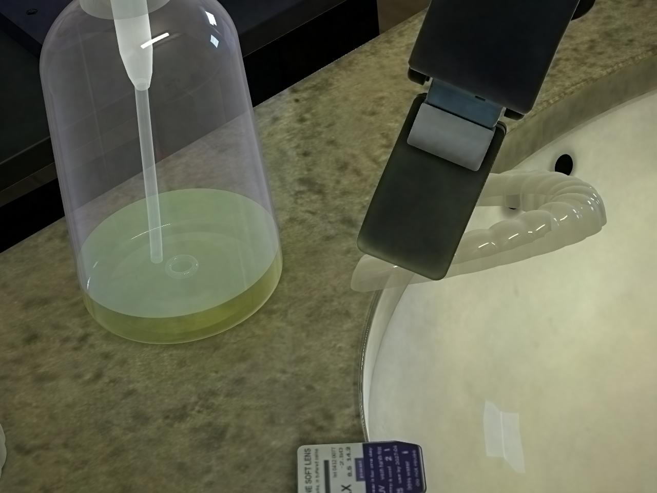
| Distance (the clear soap dispenser bottle seen at x=156, y=143, the dental retainer seen at x=547, y=194) | 9.2 in. |
| farther one between the clear soap dispenser bottle seen at x=156, y=143 and the dental retainer seen at x=547, y=194 | The clear soap dispenser bottle. |
| measured depth of point x=432, y=130 | 14.8 in. |
| point x=151, y=489 distance to camera | 24.6 in. |
| point x=258, y=17 ↔ point x=565, y=487 distance | 10.9 in. |
| point x=522, y=313 distance from point x=151, y=489 | 9.1 in. |
| depth at point x=367, y=339 | 26.6 in. |
